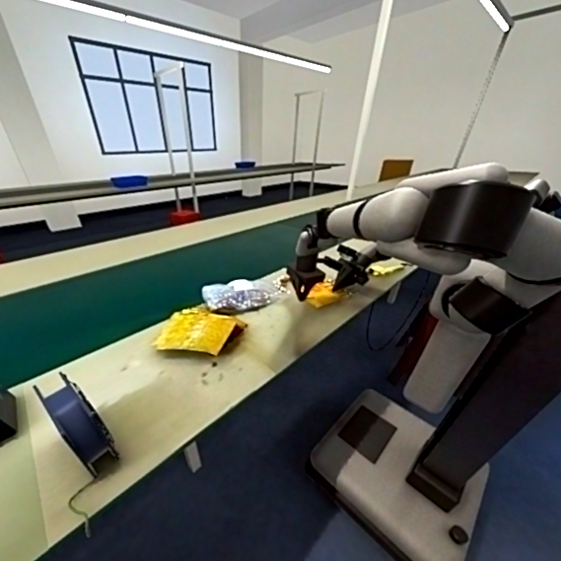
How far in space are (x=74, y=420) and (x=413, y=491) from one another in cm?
102.1

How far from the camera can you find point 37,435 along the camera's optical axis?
34.0cm

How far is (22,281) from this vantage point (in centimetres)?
80.2

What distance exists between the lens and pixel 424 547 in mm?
675

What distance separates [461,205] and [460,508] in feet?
3.304

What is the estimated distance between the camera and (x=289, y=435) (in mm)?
1117

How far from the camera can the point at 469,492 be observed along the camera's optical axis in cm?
82.4

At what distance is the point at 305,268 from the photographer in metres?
0.670

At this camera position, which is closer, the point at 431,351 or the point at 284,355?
the point at 284,355

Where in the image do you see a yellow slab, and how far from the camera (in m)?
(217, 332), 0.551 m

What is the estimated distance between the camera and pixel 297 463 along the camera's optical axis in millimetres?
1004

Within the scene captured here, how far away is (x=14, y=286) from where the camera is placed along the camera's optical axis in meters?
0.768

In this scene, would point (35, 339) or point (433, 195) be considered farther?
point (35, 339)

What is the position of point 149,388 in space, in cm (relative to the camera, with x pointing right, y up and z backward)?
(-27.2, -22.6, -44.8)

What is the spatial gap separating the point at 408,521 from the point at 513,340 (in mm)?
627

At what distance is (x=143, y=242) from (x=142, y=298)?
582 mm

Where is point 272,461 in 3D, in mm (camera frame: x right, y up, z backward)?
(-47, -810, -997)

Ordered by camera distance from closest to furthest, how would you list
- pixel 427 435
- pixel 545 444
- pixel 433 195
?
pixel 433 195 < pixel 427 435 < pixel 545 444
